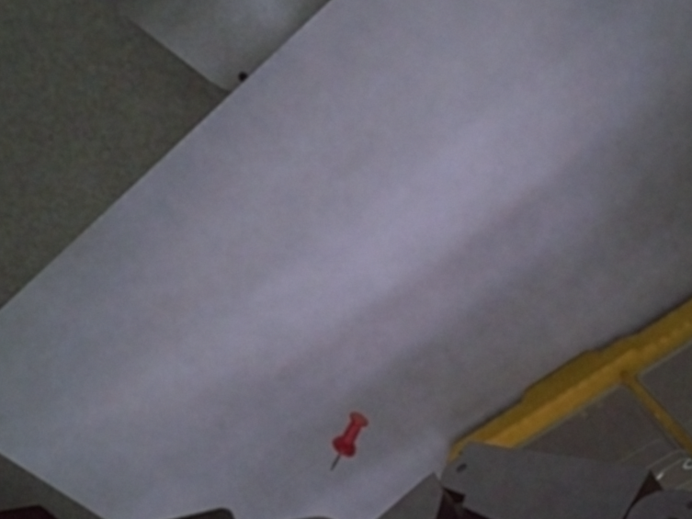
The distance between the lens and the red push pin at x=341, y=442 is 15.7 centimeters.
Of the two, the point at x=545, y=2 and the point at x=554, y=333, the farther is the point at x=554, y=333.
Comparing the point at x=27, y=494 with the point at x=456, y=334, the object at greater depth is the point at x=27, y=494.
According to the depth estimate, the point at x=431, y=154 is 25.1 centimeters from the camera.
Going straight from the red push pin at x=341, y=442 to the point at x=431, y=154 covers 16.5 centimeters.
